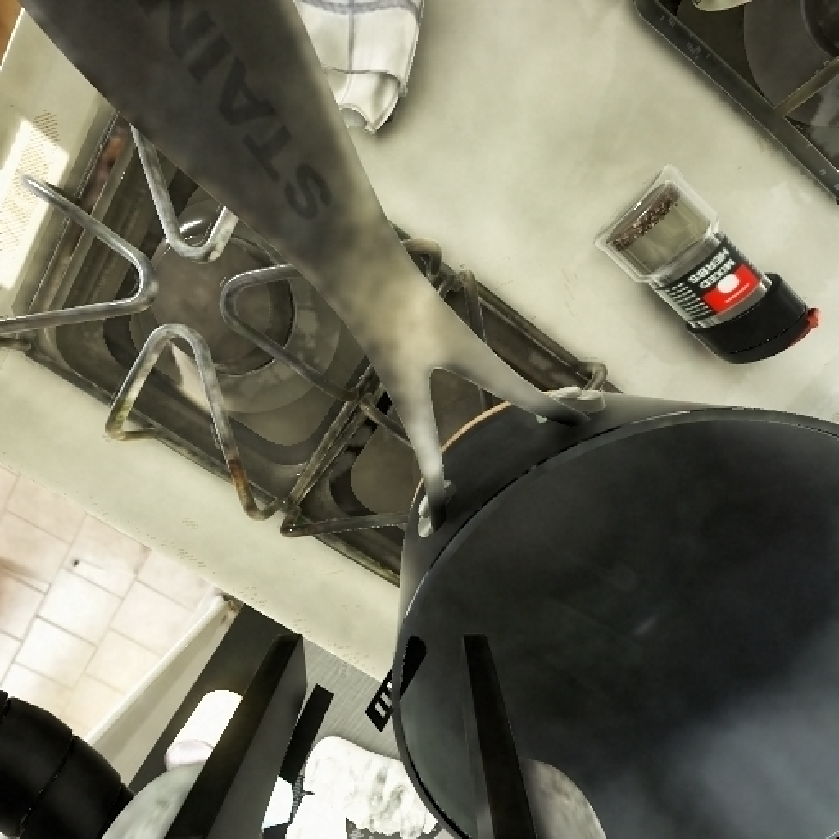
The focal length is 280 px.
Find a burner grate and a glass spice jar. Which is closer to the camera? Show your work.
Burner grate: at (380, 520), depth ~ 17.1 cm
Glass spice jar: at (651, 241), depth ~ 14.6 cm
Comparison: 14.6 < 17.1
Answer: glass spice jar
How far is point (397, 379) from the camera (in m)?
0.05
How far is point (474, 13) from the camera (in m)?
0.16
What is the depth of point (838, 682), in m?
0.10
